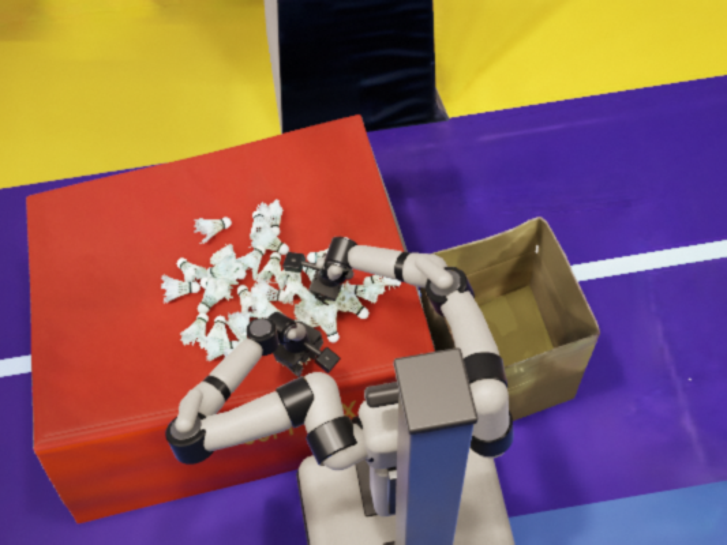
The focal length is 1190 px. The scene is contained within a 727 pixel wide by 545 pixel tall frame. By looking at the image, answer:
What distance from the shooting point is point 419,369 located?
1864 mm

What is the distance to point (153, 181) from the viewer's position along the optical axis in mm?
2997

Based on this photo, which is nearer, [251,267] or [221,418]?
[221,418]

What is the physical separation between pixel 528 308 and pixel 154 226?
1052mm

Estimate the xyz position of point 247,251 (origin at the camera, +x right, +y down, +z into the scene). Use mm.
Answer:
(-282, -51, 2893)

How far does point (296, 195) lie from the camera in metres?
2.971

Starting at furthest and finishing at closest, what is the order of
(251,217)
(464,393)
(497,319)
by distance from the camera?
(497,319)
(251,217)
(464,393)

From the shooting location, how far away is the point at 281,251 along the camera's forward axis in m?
2.870

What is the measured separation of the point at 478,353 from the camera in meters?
2.252

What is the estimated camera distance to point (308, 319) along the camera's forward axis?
2757 mm

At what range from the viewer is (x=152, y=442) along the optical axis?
2745mm

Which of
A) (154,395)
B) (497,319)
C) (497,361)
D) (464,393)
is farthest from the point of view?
(497,319)

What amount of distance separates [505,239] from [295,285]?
1.858ft

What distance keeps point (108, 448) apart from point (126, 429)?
83mm

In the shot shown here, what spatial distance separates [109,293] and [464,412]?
1278 mm

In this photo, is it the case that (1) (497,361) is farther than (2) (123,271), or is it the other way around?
(2) (123,271)

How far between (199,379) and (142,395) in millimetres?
134

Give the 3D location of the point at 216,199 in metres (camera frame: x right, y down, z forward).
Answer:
(-0.367, -0.182, 2.968)

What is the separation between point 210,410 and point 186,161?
2.839 feet

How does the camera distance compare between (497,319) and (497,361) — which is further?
(497,319)

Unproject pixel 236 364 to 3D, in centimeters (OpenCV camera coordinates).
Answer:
(-26.0, 18.9, 243.9)

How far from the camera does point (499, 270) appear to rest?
10.323ft

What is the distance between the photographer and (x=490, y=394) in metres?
2.203
